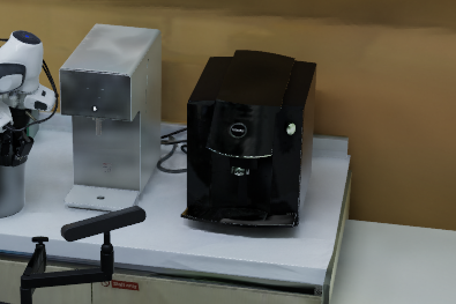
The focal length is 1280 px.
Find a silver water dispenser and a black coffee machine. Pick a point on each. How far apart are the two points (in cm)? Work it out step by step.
Silver water dispenser: at (118, 148), depth: about 325.5 cm
Black coffee machine: at (228, 140), depth: about 307.3 cm
Offset across the image: about 28.2 cm
Depth offset = 325.5 - 307.3 = 18.2 cm
Straight-line distance = sqrt(offset across the image^2 + depth offset^2) = sqrt(28.2^2 + 18.2^2) = 33.6 cm
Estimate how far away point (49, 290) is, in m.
3.181
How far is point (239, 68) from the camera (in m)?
3.237
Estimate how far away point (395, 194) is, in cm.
360.6
